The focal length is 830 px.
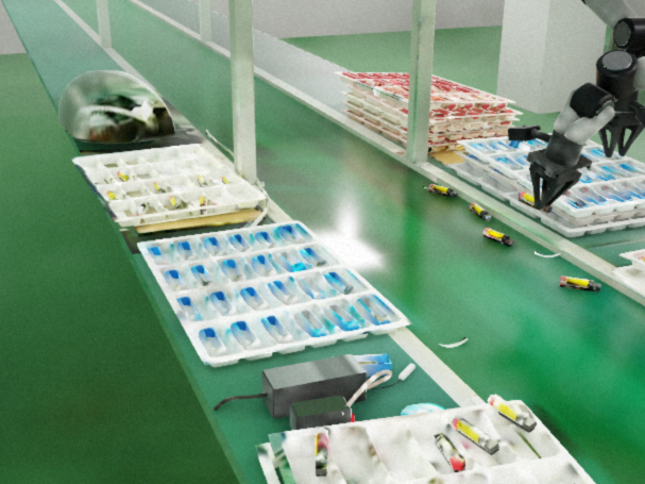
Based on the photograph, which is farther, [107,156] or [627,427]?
[107,156]

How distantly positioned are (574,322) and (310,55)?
2.354 m

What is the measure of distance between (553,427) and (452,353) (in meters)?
0.208

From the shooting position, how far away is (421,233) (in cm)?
165.5

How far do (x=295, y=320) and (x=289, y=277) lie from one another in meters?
0.133

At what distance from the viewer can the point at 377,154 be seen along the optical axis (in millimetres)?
2164

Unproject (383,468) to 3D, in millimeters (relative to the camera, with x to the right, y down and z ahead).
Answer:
(65, 243, 894)

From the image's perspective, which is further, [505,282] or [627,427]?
[505,282]

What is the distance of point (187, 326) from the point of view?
1.224 m

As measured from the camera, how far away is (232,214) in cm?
169.4

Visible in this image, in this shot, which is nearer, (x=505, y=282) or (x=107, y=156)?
(x=505, y=282)

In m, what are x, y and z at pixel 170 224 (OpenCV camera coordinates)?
(-0.298, -0.033, 1.636)

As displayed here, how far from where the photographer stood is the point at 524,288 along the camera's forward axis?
1.423 metres

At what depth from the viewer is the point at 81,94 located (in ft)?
7.132

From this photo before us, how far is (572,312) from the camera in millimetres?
1343

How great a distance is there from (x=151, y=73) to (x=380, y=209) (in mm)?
1644

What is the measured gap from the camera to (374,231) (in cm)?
166.4
